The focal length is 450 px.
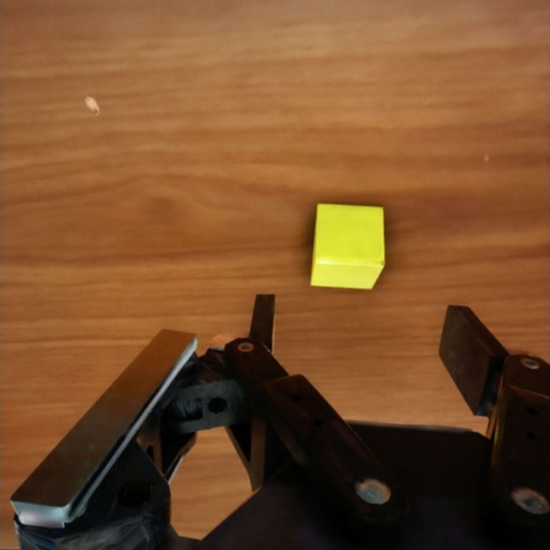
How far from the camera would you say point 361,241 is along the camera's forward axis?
0.19m

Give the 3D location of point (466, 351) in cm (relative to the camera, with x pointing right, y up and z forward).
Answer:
(6.2, -2.5, 14.5)

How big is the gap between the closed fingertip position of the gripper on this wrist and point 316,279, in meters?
0.04

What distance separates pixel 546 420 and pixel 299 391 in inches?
2.01

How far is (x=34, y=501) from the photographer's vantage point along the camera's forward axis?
0.07 metres

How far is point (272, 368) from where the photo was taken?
0.11 metres

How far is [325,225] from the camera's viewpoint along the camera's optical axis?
195 millimetres

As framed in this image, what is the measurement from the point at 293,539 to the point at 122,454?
35mm

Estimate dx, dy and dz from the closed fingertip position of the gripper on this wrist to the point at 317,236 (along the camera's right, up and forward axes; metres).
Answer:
(-0.013, 0.032, 0.019)

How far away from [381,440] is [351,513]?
2.7 centimetres

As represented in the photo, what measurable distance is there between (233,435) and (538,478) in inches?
2.88

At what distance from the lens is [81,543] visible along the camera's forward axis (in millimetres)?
69

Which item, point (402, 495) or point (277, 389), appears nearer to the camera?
point (402, 495)

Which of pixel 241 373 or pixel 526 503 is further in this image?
pixel 241 373

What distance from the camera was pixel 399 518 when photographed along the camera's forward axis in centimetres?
7.0

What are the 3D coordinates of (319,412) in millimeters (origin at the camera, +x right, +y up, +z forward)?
(9, -28, 92)

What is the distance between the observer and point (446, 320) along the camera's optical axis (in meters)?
0.16

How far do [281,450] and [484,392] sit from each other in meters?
0.07

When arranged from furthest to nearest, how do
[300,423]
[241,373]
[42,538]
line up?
[241,373]
[300,423]
[42,538]

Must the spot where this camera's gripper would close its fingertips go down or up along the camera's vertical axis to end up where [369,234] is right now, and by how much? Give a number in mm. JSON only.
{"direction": "up", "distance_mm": 33}

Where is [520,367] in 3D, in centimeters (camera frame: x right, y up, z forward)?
(6.5, -2.5, 12.0)

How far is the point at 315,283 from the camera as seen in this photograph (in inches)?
8.29

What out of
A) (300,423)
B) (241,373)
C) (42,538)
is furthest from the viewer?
(241,373)

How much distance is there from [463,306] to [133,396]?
119 millimetres

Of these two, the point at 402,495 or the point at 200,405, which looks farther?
the point at 200,405

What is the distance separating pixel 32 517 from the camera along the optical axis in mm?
69

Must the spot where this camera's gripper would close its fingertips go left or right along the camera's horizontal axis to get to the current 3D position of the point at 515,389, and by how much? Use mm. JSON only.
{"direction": "right", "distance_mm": 24}
